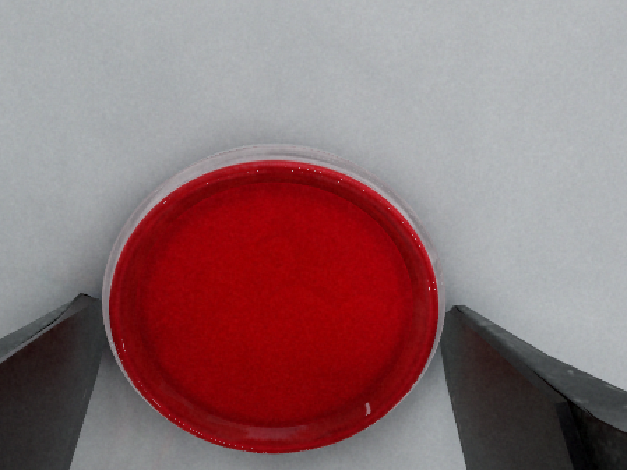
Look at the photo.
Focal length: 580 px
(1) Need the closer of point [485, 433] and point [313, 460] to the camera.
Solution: point [485, 433]
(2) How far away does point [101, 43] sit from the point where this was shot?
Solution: 0.126 m
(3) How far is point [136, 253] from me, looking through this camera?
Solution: 0.129 m
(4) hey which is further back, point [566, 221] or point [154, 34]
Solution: point [566, 221]
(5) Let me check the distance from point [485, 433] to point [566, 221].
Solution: 0.058 m
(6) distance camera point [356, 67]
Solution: 0.131 m
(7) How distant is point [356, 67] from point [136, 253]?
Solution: 0.065 m
